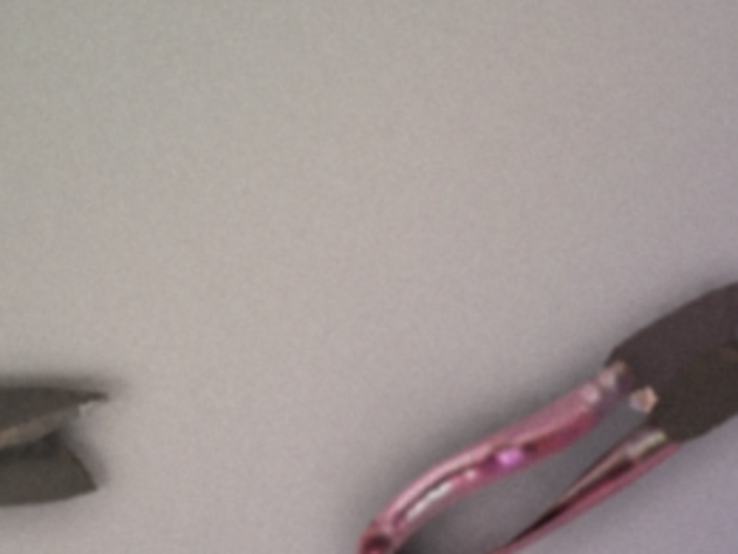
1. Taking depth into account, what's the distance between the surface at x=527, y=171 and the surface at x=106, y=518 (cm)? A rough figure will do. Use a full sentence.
The distance of the surface at x=527, y=171 from the surface at x=106, y=518 is about 12 cm.
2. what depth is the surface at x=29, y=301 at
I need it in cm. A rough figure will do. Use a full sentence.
In this image, the depth of the surface at x=29, y=301 is roughly 32 cm.
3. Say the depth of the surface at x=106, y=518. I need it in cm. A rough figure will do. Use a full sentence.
Along the camera's viewing axis, the surface at x=106, y=518 is 29 cm out.
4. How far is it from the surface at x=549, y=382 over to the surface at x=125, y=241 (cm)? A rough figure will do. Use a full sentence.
Measured in 3D, the distance from the surface at x=549, y=382 to the surface at x=125, y=241 is 10 cm.
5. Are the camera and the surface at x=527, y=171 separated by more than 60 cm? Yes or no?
no
